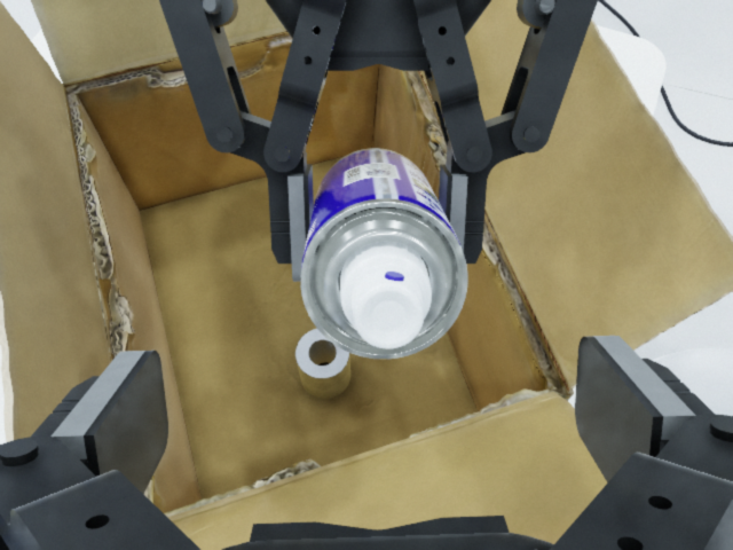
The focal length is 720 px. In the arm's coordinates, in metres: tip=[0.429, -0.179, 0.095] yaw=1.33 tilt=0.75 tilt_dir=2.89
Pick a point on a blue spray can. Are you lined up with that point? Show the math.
Blue spray can: at (369, 250)
Going straight down, the gripper lands at: (367, 511)
Offset right in the image ≈ 0.001 m
Offset up in the image ≈ 0.036 m
Image right, in the arm's axes = (cos(yaw), sin(yaw)) = (cos(1.33), sin(1.33)) = (0.238, 0.971)
Image up, in the arm's axes = (-sin(yaw), cos(yaw)) = (-0.971, 0.238)
Move = offset right * image right + offset up * image up = 0.001 * (0.238, 0.971) + 0.036 * (-0.971, 0.238) = (-0.035, 0.010) m
New position = tip + move = (0.429, -0.179) + (-0.035, 0.010) = (0.394, -0.169) m
Length of the move = sqrt((-0.035)^2 + 0.010^2) = 0.036 m
Lined up (within 0.02 m)? 0.036 >= 0.02, so no
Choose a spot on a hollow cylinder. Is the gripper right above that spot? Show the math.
Hollow cylinder: at (313, 355)
Going straight down, the gripper lands at: (367, 511)
Offset right in the image ≈ -0.035 m
Offset up in the image ≈ 0.134 m
Image right, in the arm's axes = (cos(yaw), sin(yaw)) = (cos(1.33), sin(1.33)) = (0.238, 0.971)
Image up, in the arm's axes = (-sin(yaw), cos(yaw)) = (-0.971, 0.238)
Move = offset right * image right + offset up * image up = -0.035 * (0.238, 0.971) + 0.134 * (-0.971, 0.238) = (-0.138, -0.002) m
New position = tip + move = (0.429, -0.179) + (-0.138, -0.002) = (0.291, -0.181) m
Length of the move = sqrt((-0.138)^2 + (-0.002)^2) = 0.138 m
Lined up (within 0.02 m)? 0.138 >= 0.02, so no
